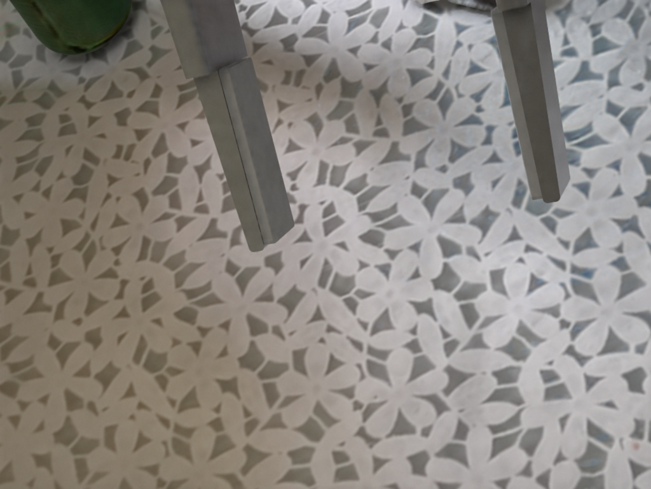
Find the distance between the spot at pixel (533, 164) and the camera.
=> 346 millimeters
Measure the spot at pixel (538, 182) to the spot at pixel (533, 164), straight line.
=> 5 millimeters
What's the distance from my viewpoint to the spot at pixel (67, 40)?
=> 629 millimeters
